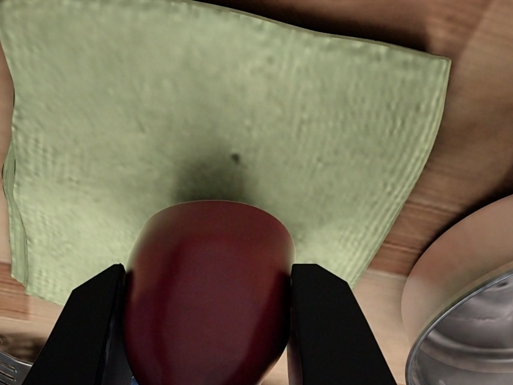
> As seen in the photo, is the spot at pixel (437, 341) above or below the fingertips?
below
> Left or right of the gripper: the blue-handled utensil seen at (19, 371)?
left
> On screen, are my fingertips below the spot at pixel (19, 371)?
no
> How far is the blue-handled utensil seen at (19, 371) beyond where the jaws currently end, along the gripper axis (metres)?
0.017 metres
